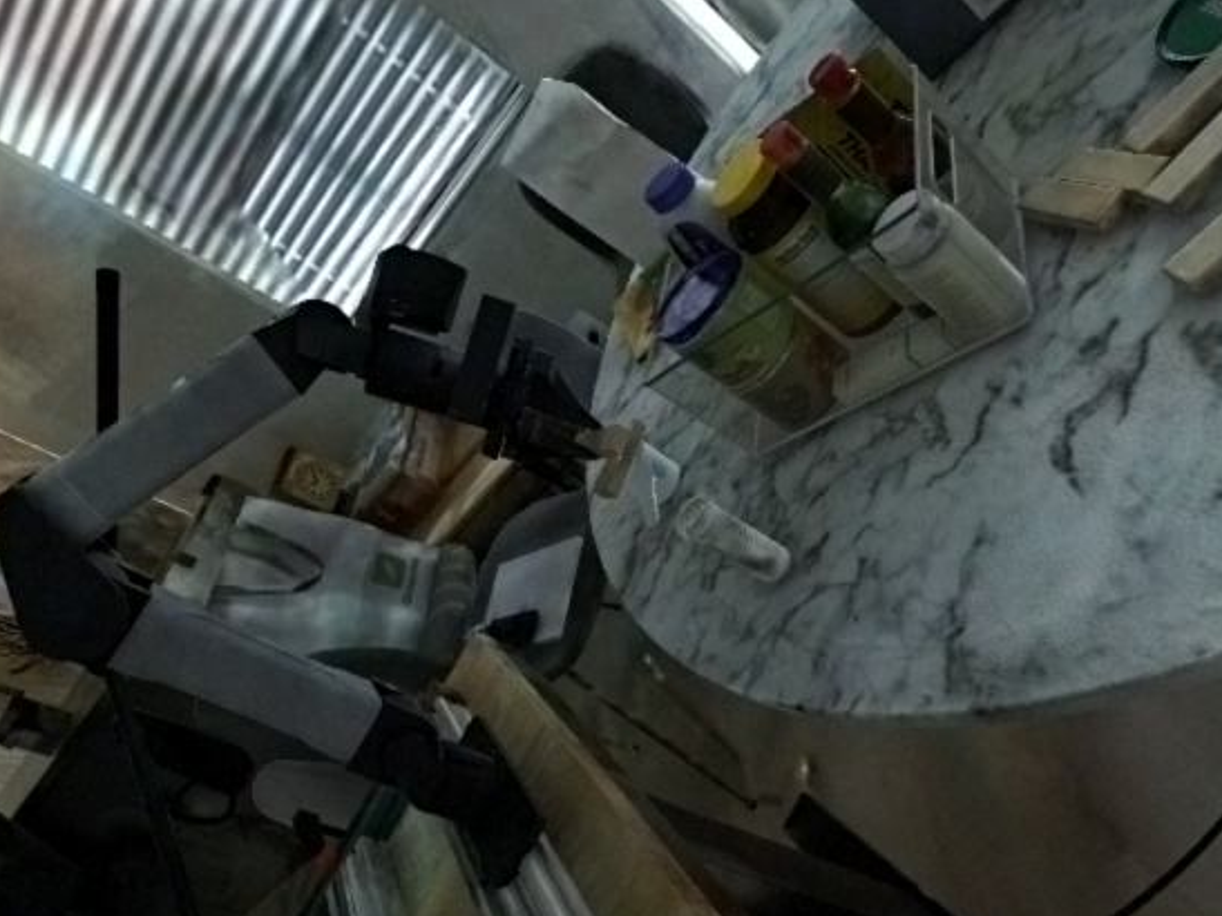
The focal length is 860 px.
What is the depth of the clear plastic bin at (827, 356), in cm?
61.2
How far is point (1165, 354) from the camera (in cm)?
46.7
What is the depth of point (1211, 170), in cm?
48.7
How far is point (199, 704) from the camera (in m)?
1.81
